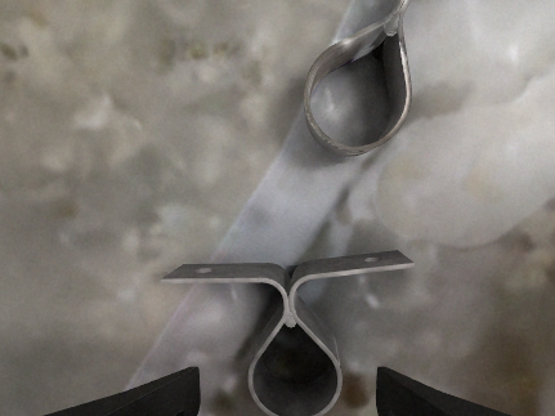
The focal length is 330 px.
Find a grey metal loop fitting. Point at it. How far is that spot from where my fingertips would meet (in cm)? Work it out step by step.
Where the fingertips would meet: pixel (288, 384), depth ~ 11.1 cm
Grey metal loop fitting: pixel (347, 49), depth ~ 11.6 cm
Ahead = object depth - fingertip depth = 11.6 - 11.1 = 0.5 cm
Right of the fingertips ~ 2.1 cm
Down from the fingertips ~ -11.6 cm
Total distance = sqrt(ahead**2 + right**2 + down**2) = sqrt(0.5**2 + 2.1**2 + (-11.6)**2) = 11.8 cm
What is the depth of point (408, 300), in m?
0.15
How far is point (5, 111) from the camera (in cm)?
13.9
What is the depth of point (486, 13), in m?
0.13
